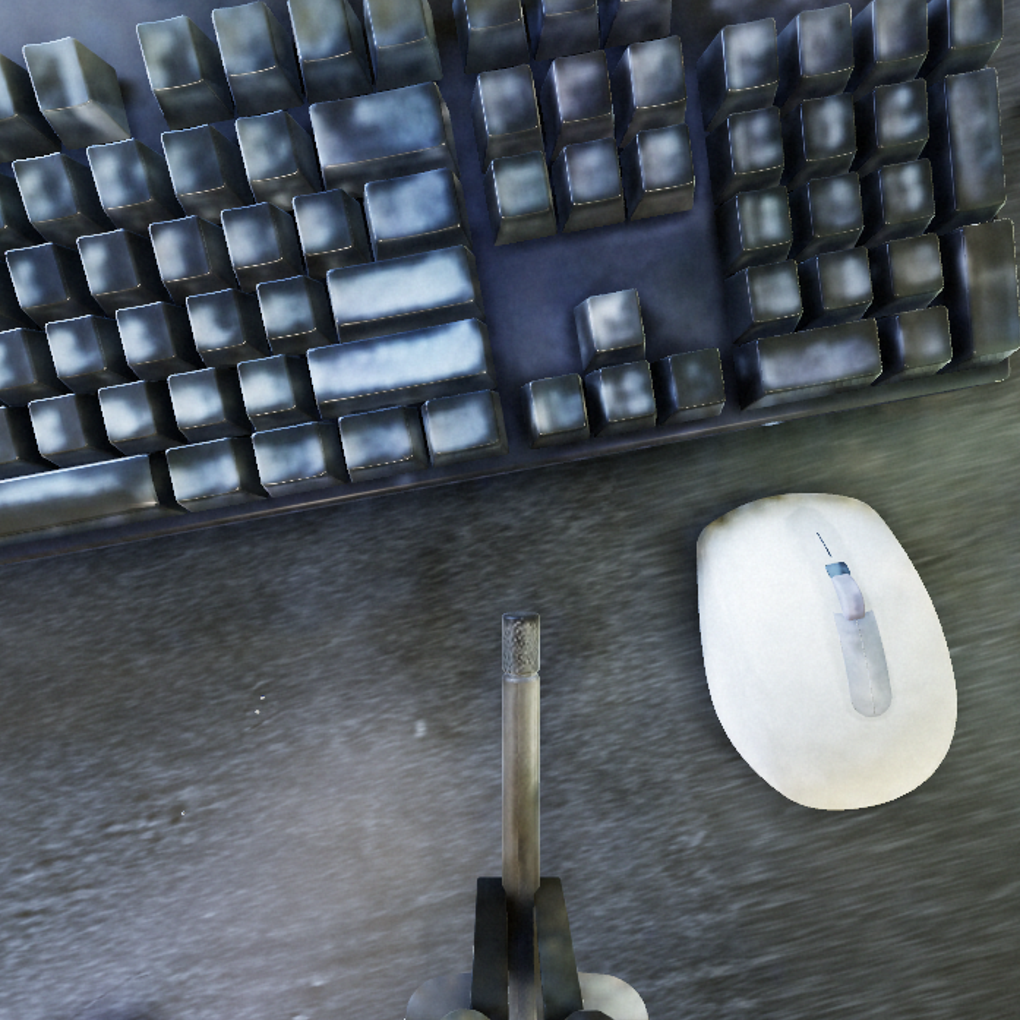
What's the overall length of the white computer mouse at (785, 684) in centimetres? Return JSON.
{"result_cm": 9.1}
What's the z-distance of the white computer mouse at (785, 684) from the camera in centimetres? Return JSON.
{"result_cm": 13.7}
